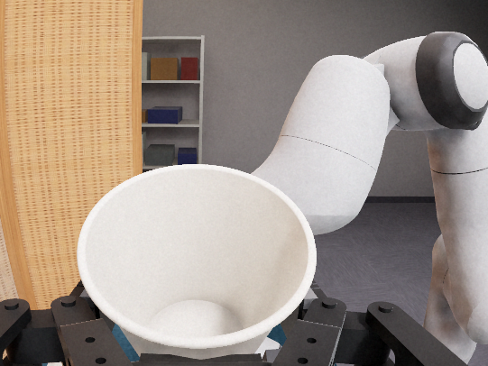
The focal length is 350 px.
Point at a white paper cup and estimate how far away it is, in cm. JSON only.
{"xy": [205, 276], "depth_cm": 16.5}
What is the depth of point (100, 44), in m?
1.042
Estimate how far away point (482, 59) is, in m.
0.258
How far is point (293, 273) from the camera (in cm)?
11.2
